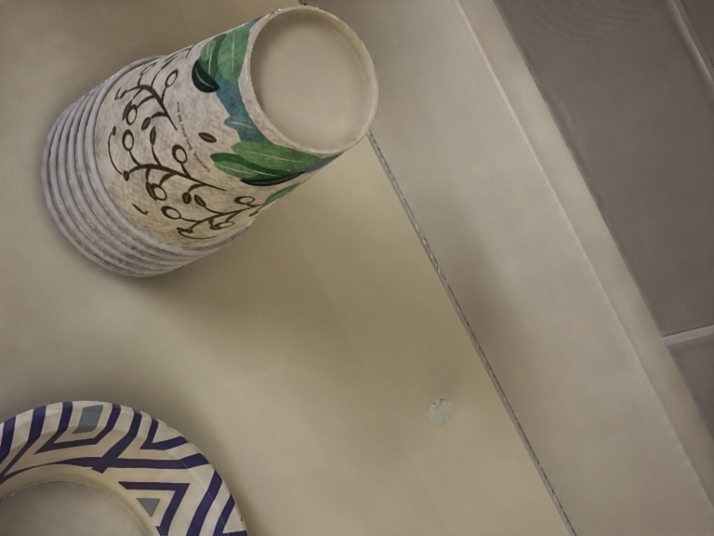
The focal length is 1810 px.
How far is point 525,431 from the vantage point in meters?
0.915

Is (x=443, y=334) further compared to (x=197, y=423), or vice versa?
(x=443, y=334)

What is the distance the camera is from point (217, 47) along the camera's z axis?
70.2 cm

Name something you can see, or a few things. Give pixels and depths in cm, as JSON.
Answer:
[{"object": "stacked cup", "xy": [165, 145], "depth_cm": 72.2}]

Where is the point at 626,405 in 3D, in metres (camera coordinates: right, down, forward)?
(0.126, 0.064, 0.850)

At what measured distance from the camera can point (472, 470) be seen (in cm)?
89.6

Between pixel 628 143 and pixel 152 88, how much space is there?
0.216 m

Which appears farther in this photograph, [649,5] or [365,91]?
[649,5]

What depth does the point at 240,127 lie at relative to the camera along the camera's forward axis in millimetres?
687

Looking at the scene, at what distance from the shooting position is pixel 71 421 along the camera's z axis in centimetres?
74.6

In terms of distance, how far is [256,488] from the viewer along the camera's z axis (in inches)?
32.63

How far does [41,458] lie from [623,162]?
28.6 centimetres

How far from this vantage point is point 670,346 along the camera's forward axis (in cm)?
83.9

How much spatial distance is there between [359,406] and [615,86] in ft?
0.652

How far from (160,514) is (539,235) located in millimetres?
217

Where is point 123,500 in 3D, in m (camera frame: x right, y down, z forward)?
(-0.102, 0.101, 0.789)

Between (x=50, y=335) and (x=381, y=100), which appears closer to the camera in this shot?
(x=50, y=335)

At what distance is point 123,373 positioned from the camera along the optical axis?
0.805 meters
